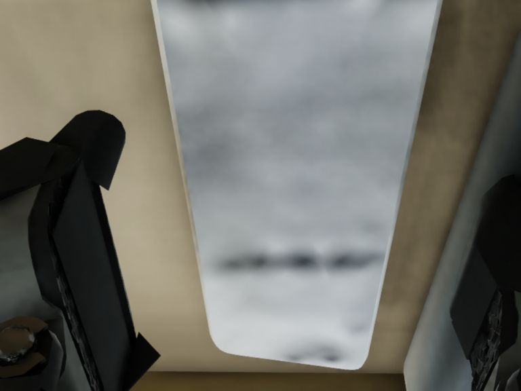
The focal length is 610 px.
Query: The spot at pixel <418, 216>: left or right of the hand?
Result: Right
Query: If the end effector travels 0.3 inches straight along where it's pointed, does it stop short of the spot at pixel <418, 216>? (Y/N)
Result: Y
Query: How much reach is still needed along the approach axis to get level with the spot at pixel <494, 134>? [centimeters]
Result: Roughly 1 centimeter
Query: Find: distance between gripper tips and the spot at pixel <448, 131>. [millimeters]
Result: Roughly 41 millimeters
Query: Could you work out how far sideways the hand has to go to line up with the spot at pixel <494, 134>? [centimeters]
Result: Right: 4 centimeters
